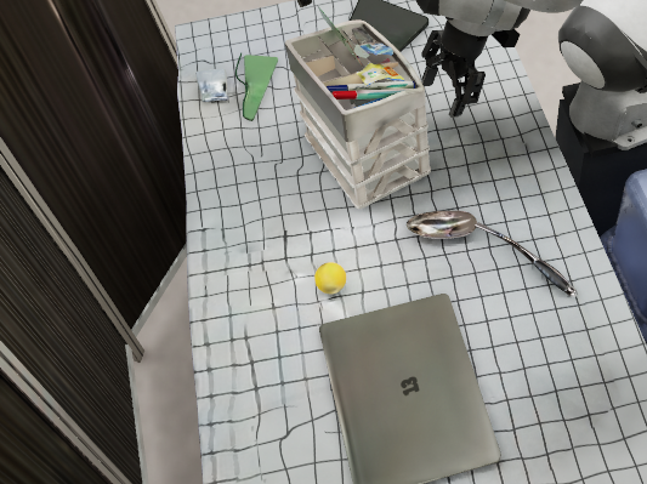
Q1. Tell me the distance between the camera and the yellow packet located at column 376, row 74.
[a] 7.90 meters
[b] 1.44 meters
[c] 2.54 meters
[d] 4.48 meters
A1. [b] 1.44 meters

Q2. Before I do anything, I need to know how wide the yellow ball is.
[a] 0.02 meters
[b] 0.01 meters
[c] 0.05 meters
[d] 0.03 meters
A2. [c] 0.05 meters

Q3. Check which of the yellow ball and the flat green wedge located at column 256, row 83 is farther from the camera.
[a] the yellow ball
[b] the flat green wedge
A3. [b] the flat green wedge

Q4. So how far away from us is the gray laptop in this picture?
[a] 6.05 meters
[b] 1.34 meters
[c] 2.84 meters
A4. [b] 1.34 meters

